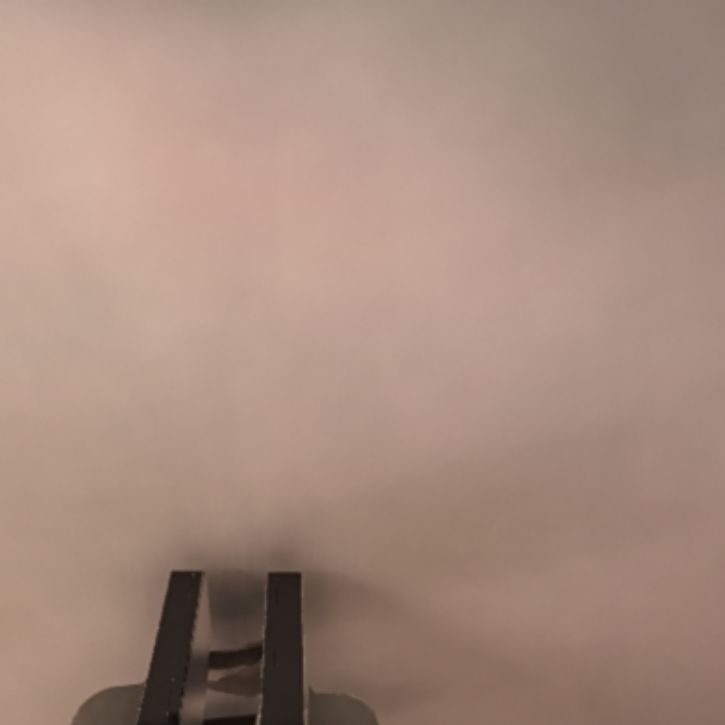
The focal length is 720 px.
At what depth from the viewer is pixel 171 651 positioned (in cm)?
11.6

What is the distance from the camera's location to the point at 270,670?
0.375 ft

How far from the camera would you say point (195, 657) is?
12.0 centimetres

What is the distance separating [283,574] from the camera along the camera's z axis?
0.136 m

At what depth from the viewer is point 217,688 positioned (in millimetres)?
144

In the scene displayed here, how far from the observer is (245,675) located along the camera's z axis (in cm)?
14.5
